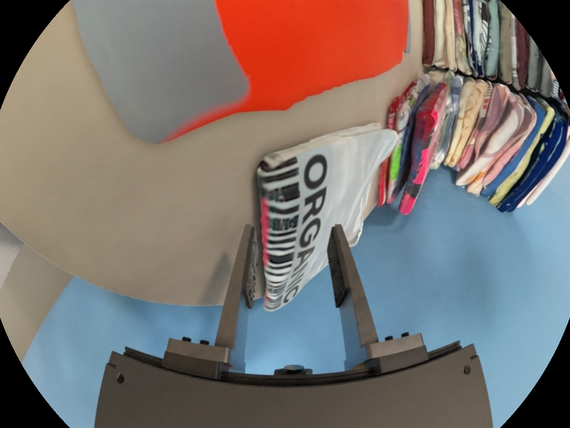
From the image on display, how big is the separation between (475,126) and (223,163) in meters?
0.60

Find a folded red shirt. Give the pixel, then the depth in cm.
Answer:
(433, 116), 23.8 cm

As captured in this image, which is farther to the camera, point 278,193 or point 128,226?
point 278,193

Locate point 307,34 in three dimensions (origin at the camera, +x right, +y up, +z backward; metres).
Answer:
(0.015, 0.126, -0.108)

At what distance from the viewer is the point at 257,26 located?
8.4 centimetres

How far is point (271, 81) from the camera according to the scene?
0.370ft

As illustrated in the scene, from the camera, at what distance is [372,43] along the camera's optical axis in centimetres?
16.2

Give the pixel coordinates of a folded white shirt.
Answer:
[349, 163]

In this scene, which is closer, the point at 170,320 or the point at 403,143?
the point at 403,143

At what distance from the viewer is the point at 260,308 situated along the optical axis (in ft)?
1.33

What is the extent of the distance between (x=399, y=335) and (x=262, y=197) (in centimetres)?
37.3

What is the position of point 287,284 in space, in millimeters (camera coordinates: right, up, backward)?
(3, -82, -232)

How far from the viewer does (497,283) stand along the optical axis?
0.29 m

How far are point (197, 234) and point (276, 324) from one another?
0.32 metres

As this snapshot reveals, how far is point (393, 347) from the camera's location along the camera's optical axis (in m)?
0.06

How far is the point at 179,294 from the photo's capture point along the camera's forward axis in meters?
0.14

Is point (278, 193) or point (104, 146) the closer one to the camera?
point (104, 146)

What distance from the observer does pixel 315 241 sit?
0.21 metres

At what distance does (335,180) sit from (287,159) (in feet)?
0.21
